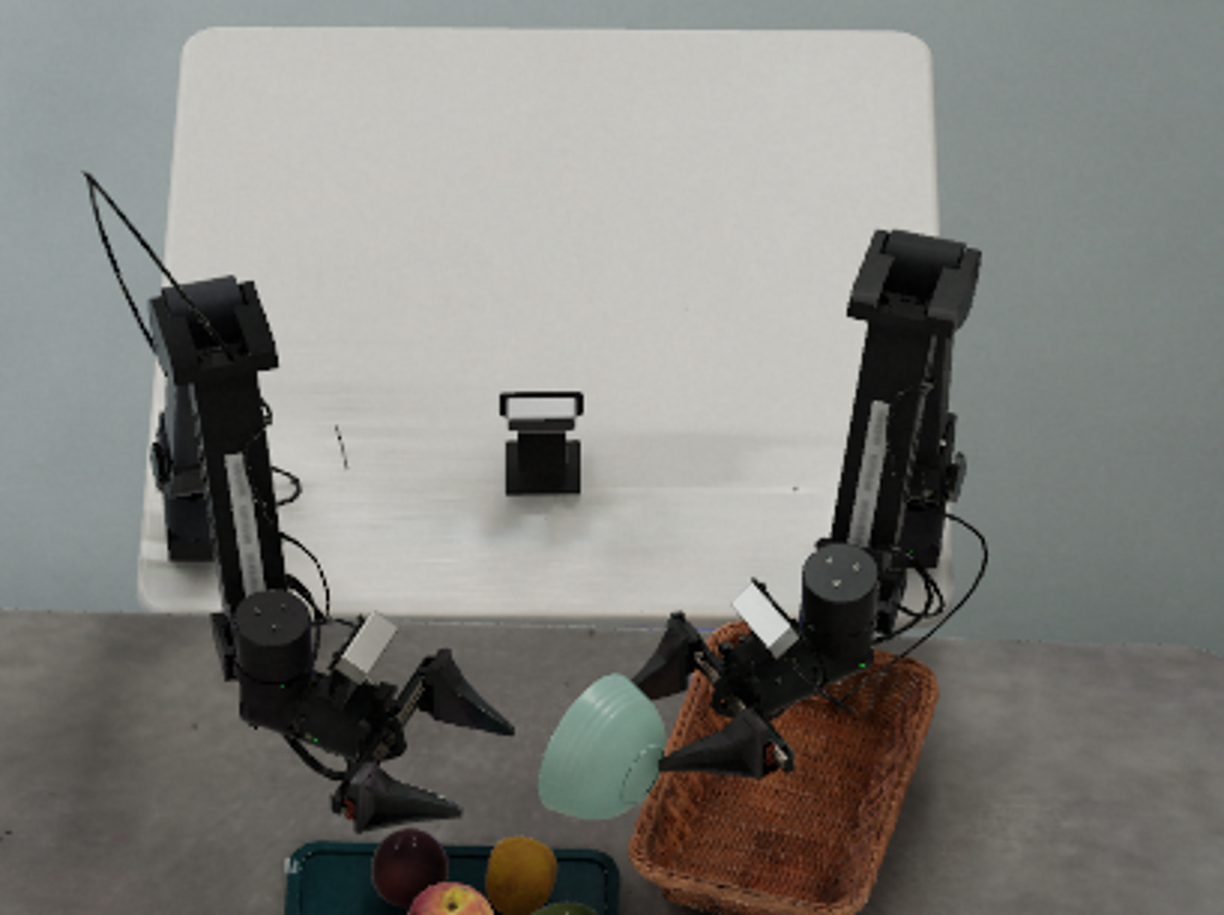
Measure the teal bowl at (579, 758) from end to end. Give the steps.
Physical size: about 11.6 cm
Endpoints: (549, 810), (653, 705)
Apparent size = sqrt((653 - 549)^2 + (810 - 705)^2) = 148 px
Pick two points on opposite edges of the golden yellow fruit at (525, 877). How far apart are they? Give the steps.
Physical size: about 5.8 cm
Endpoints: (485, 877), (556, 877)
Apparent size = 556 - 485 = 71 px
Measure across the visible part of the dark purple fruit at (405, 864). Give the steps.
Physical size: about 6.3 cm
Endpoints: (376, 887), (439, 840)
Apparent size = sqrt((439 - 376)^2 + (887 - 840)^2) = 79 px
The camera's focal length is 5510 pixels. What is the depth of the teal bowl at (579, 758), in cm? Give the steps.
Distance from the camera = focal length * physical size / apparent size = 5510 * 11.6 / 148 = 431.9 cm
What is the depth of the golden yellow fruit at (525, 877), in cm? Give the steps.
Distance from the camera = focal length * physical size / apparent size = 5510 * 5.8 / 71 = 450.1 cm
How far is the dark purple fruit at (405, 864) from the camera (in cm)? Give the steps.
Distance from the camera = focal length * physical size / apparent size = 5510 * 6.3 / 79 = 439.4 cm
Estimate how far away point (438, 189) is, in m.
5.014
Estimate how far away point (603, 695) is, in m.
4.303
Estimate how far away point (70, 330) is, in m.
5.992
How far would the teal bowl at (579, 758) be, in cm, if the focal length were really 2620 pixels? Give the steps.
Distance from the camera = focal length * physical size / apparent size = 2620 * 11.6 / 148 = 205.4 cm
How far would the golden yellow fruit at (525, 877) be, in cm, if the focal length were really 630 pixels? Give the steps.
Distance from the camera = focal length * physical size / apparent size = 630 * 5.8 / 71 = 51.5 cm
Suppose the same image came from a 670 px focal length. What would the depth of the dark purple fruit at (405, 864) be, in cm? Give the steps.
Distance from the camera = focal length * physical size / apparent size = 670 * 6.3 / 79 = 53.4 cm
